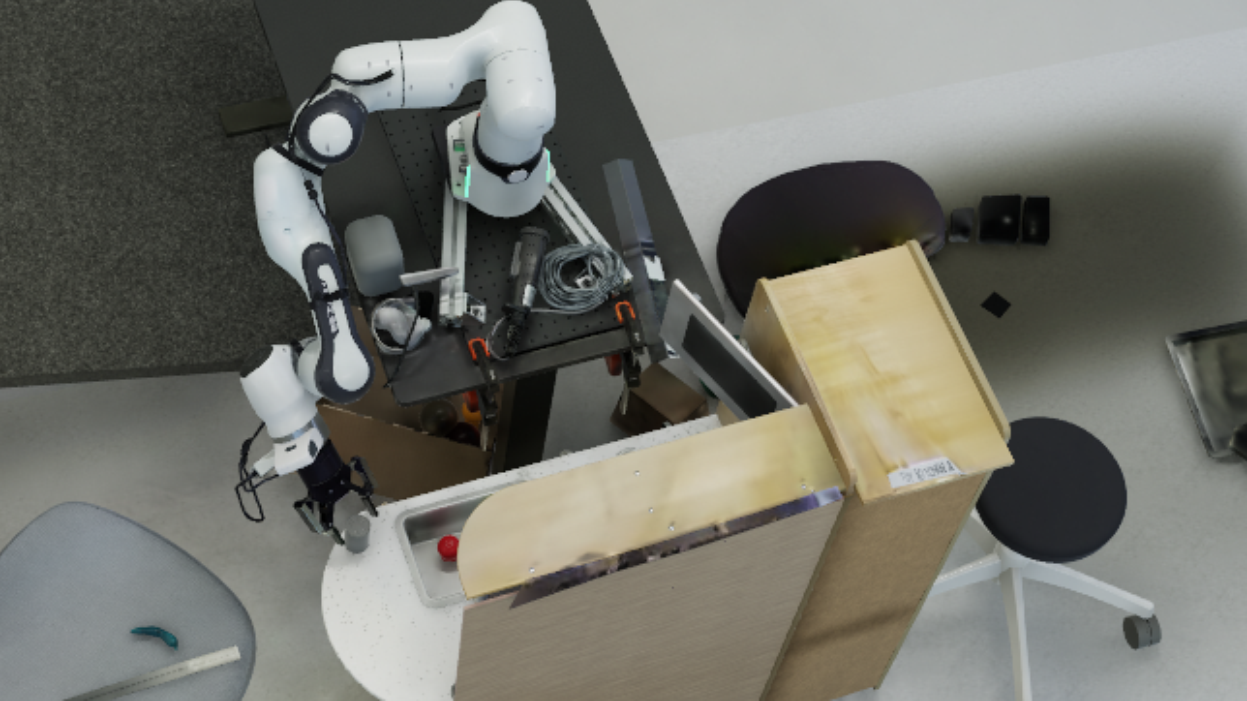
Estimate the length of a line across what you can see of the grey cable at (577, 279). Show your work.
Real size ≈ 12.3 cm
Edges: (577, 243), (577, 313)
Size in pixels = 313 - 243 = 70 px
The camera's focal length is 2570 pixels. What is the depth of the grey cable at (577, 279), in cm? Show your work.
Distance = focal length · real size / size in pixels = 2570 · 12.3 / 70 = 451.6 cm
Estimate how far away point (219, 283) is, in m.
5.214
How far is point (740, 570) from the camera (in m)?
4.099
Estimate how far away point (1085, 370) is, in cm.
535.2
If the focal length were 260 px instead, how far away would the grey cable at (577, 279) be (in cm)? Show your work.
Distance = focal length · real size / size in pixels = 260 · 12.3 / 70 = 45.7 cm
